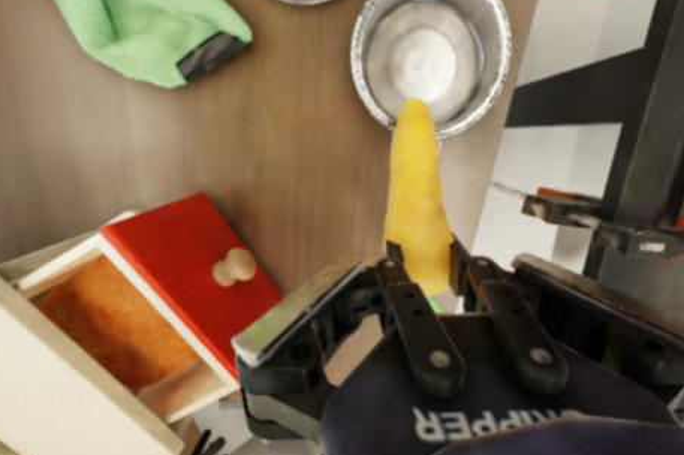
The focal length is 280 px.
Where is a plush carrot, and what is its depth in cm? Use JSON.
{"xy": [413, 168], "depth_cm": 14.0}
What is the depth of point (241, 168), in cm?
22.2
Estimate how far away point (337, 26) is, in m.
0.195
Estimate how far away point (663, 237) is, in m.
0.193
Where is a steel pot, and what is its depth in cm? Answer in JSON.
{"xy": [410, 18], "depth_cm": 19.3}
